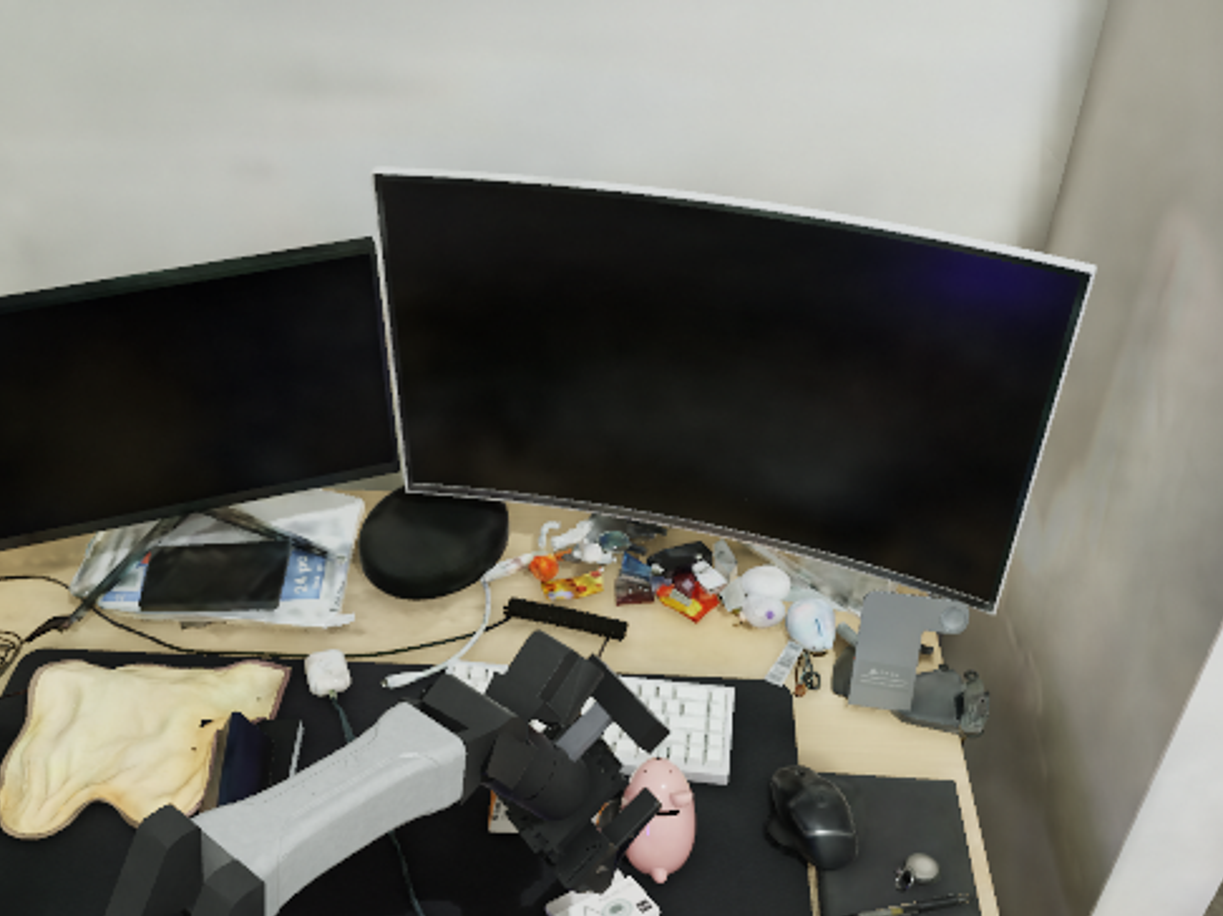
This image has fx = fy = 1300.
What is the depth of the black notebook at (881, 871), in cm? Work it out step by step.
Physical size ≈ 15.8 cm
Edges: (815, 882), (971, 858)
Size in pixels = √((971 - 815)² + (882 - 858)²) = 158 px
Depth = focal length · physical size / size in pixels = 1300 · 15.8 / 158 = 130.0 cm
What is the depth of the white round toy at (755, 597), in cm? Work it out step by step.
Physical size ≈ 7.7 cm
Edges: (719, 597), (784, 597)
Size in pixels = 784 - 719 = 65 px
Depth = focal length · physical size / size in pixels = 1300 · 7.7 / 65 = 154.0 cm
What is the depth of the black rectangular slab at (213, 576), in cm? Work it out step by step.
Physical size ≈ 17.1 cm
Edges: (145, 576), (286, 576)
Size in pixels = 286 - 145 = 141 px
Depth = focal length · physical size / size in pixels = 1300 · 17.1 / 141 = 157.7 cm
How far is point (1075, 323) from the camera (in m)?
1.196
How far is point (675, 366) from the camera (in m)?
1.416
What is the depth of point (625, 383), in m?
1.451
